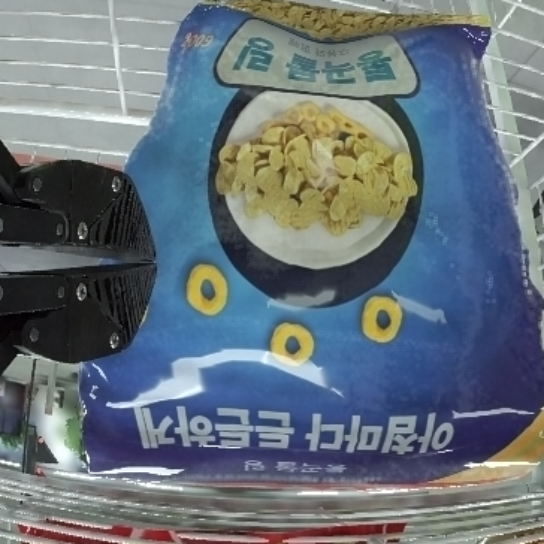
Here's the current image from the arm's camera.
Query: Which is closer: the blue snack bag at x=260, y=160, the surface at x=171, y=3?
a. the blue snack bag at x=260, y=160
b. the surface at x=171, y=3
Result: a
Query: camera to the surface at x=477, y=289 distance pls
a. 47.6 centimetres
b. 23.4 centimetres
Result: b
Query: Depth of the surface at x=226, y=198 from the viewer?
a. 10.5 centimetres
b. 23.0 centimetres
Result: b
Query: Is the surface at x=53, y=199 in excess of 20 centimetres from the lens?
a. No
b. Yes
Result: a
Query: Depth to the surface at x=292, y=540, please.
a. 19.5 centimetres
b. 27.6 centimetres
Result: a
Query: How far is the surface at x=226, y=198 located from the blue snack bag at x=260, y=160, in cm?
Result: 2.4 centimetres
